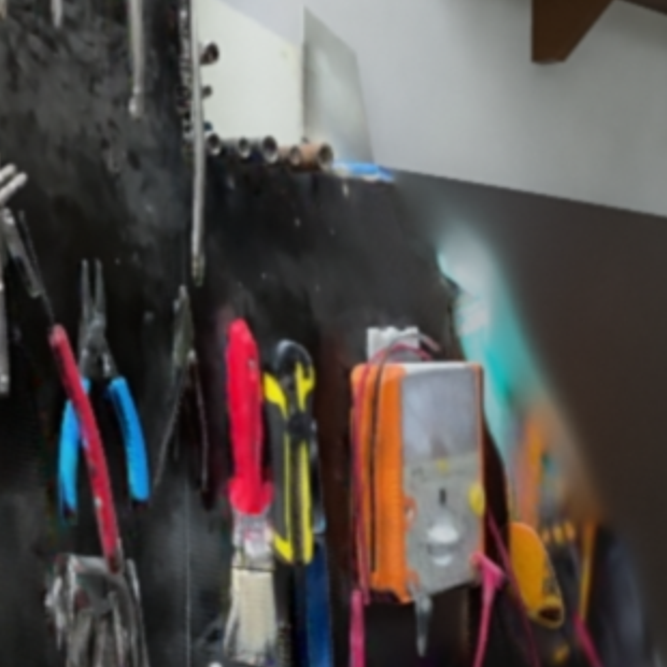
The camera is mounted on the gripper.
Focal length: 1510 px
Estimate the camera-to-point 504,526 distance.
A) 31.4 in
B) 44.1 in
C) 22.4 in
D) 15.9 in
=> B
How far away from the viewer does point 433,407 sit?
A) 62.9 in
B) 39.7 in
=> B
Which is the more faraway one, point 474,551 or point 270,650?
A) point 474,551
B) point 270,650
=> A
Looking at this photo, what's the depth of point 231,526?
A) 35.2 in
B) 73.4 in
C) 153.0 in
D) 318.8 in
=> A
